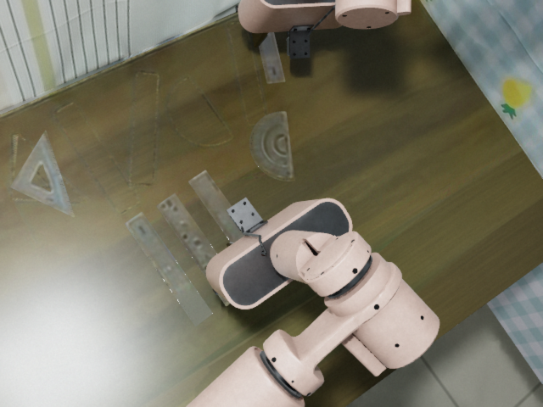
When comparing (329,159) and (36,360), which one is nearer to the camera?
(36,360)

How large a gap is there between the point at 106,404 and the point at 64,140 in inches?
13.26

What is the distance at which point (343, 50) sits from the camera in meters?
1.02

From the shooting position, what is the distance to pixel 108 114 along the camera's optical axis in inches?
35.39

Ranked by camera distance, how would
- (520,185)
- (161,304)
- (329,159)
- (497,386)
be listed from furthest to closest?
(497,386), (520,185), (329,159), (161,304)

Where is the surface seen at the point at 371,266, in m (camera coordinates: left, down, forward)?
(-0.079, 0.050, 0.533)

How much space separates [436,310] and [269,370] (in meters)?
0.46

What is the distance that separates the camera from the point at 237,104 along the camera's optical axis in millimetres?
948

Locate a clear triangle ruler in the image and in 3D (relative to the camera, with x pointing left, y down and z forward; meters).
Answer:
(25, 177), at (0.309, -0.032, 0.846)

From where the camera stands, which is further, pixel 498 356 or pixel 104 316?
pixel 498 356

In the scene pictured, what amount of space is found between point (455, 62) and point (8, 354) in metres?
0.77

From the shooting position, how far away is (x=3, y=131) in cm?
85.9

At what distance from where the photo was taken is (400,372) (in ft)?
5.47

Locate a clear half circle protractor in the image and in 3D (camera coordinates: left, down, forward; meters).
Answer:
(277, 146), at (-0.009, -0.080, 0.942)

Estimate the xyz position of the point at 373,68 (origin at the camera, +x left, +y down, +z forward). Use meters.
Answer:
(-0.155, -0.205, 1.020)

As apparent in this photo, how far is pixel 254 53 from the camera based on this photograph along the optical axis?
97.8cm

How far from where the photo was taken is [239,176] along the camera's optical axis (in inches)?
36.14

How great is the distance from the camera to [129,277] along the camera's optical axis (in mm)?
844

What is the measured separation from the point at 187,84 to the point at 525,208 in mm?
533
